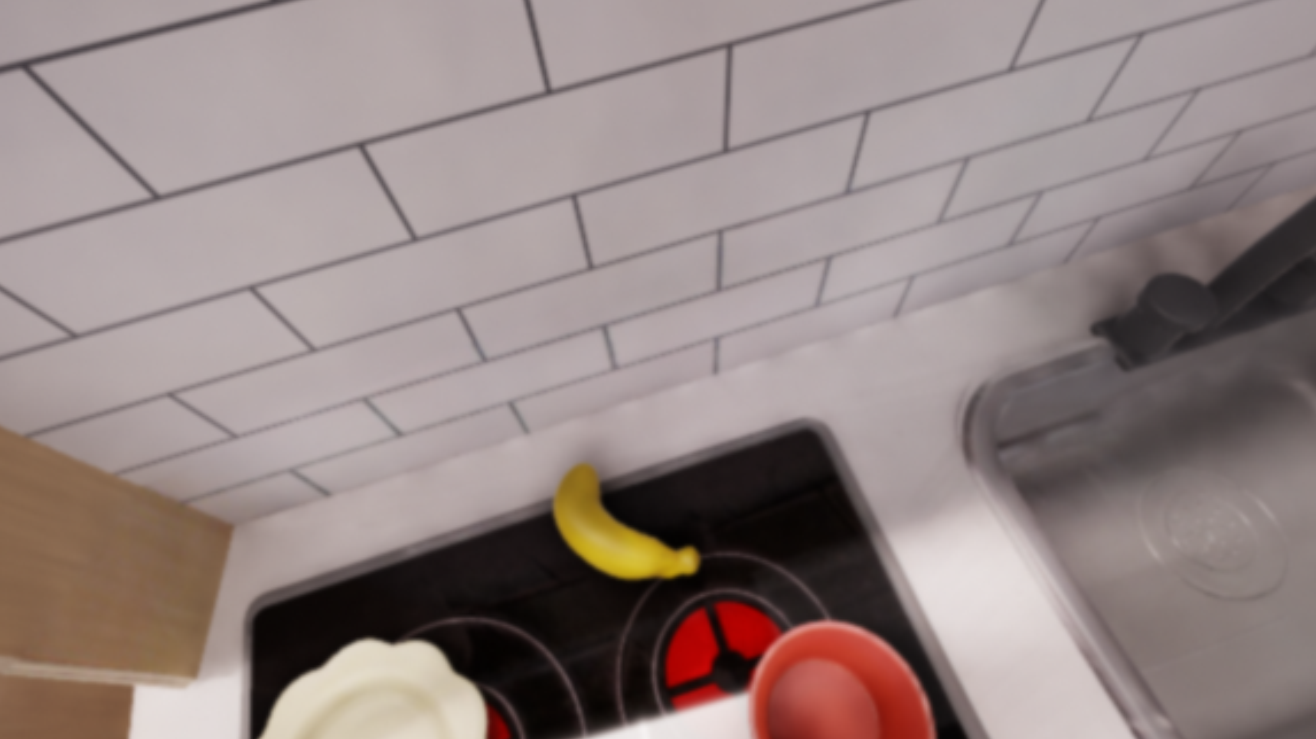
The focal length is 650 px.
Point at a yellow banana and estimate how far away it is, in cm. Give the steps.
Position in the image: (605, 538)
Endpoints: (558, 489), (670, 578)
Span in pixels = √((670 − 558)² + (578 − 489)²) = 143 px
True span ≈ 6.0 cm
Distance from the camera = focal length × true span / span in pixels = 650 × 6.0 / 143 = 27.3 cm
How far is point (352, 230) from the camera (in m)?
0.18
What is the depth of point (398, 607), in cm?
27.7
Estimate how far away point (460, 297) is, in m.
0.22
